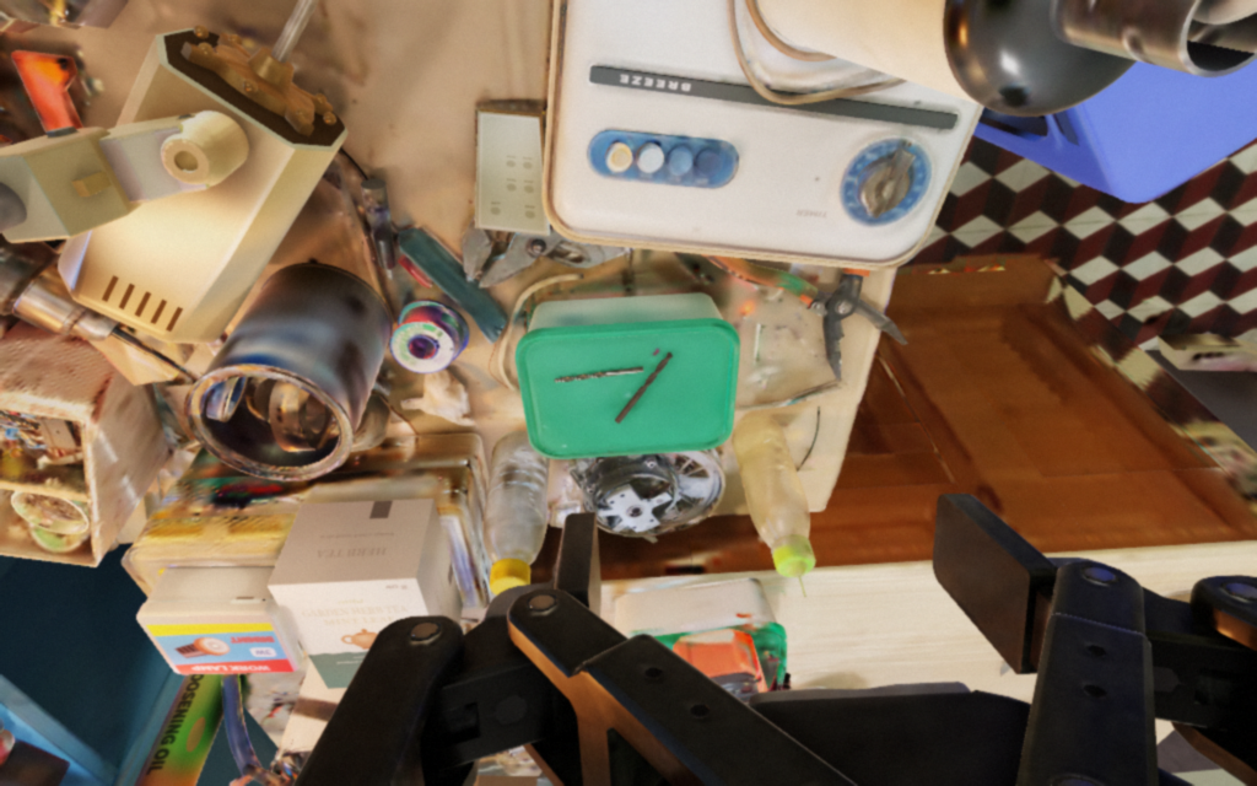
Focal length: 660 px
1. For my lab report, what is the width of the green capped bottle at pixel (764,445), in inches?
1.8 in
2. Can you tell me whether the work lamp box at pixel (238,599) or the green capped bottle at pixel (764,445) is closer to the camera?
the work lamp box
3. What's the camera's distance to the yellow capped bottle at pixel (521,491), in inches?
22.2 in
